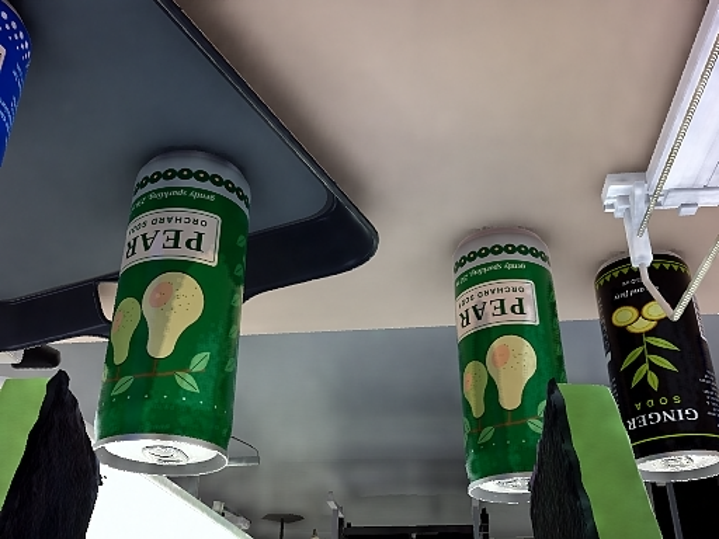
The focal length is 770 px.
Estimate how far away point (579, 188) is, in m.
0.371
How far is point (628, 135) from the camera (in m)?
0.336
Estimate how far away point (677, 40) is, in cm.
28.7
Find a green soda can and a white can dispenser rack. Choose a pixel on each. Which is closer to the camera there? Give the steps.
Green soda can: pixel (149, 402), depth ≈ 27.8 cm
White can dispenser rack: pixel (673, 173), depth ≈ 34.4 cm
Depths: 27.8 < 34.4
Closer: green soda can
